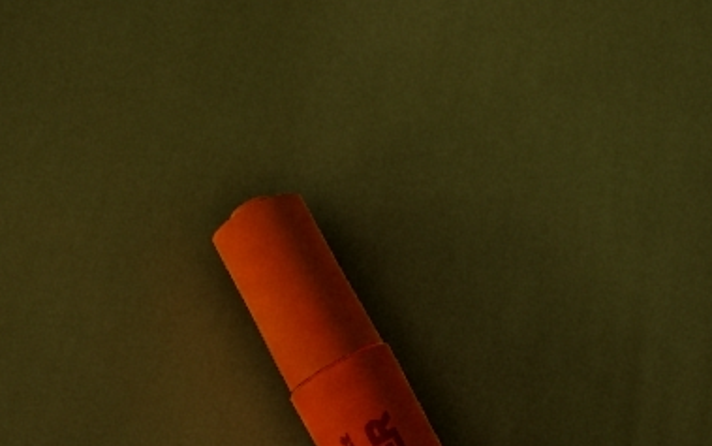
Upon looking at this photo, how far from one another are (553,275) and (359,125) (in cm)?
4.3

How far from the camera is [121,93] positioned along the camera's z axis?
16.8 cm

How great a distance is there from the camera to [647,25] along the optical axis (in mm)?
180

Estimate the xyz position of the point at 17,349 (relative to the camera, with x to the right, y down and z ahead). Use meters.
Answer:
(-0.053, 0.020, 0.154)

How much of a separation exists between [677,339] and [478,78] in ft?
0.192

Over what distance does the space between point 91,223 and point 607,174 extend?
0.294ft

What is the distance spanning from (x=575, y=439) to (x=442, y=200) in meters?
0.046

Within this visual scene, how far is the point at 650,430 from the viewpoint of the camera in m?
0.156

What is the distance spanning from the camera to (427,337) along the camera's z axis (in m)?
0.158

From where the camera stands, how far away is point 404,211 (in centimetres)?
16.5

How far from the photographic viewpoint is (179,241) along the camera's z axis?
16.1 centimetres

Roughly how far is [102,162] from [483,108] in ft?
0.220

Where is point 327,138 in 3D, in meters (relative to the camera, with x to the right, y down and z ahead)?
(-0.005, -0.015, 0.168)

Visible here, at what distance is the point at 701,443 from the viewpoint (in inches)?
6.11

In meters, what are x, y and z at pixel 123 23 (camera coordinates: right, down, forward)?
(-0.041, -0.035, 0.173)

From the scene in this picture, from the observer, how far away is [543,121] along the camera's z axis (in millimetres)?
172

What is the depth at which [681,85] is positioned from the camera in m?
0.176

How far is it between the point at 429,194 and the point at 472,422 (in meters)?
0.040
